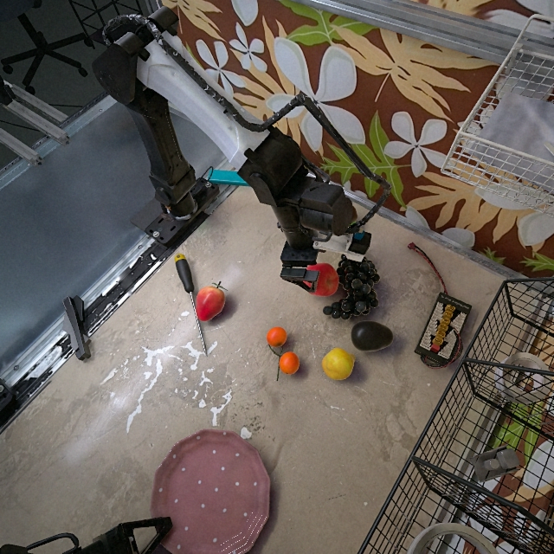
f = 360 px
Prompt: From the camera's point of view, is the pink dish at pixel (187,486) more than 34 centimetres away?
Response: Yes

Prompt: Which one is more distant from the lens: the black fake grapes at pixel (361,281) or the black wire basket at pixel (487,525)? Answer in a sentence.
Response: It would be the black fake grapes.

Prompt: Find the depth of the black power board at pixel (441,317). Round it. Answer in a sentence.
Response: That's 70 centimetres.

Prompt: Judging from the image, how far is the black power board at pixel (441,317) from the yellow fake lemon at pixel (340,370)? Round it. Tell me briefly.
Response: Close to 23 centimetres.

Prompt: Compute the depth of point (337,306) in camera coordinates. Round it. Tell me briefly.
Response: Around 72 centimetres.

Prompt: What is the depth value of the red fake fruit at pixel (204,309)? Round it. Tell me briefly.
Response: Estimated at 71 centimetres.

